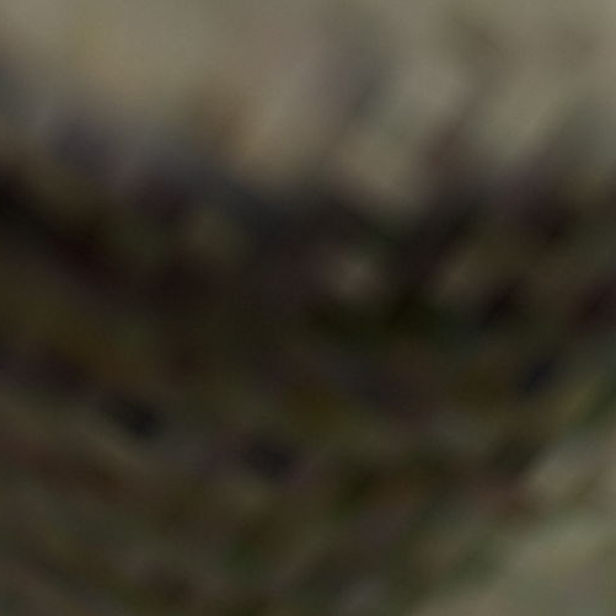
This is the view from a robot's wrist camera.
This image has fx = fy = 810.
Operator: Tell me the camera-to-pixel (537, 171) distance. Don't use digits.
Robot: One inch.
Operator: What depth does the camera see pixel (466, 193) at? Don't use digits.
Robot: One inch.
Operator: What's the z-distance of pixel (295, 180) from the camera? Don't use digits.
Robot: One inch.
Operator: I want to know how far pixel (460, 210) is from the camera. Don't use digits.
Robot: One inch.
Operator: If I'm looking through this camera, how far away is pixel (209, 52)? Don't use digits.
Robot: One inch.
